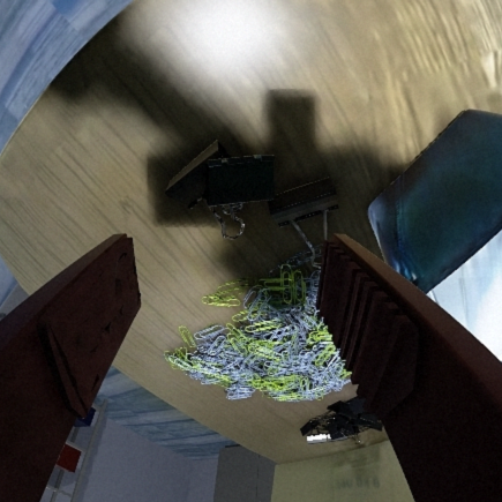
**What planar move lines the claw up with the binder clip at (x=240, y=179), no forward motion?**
0.6 cm right and 1.7 cm up.

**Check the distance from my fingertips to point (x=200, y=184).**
I'd put it at 10.1 cm.

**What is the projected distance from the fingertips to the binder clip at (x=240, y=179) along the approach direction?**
I'd say 8.5 cm.

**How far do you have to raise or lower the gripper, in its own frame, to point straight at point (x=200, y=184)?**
It's 1.4 cm up.

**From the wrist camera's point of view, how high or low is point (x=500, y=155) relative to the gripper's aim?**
Approximately 4.7 cm up.

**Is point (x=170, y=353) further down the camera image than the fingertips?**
Yes.

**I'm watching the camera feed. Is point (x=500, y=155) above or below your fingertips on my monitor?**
Point (x=500, y=155) appears above the fingertips in the photo.

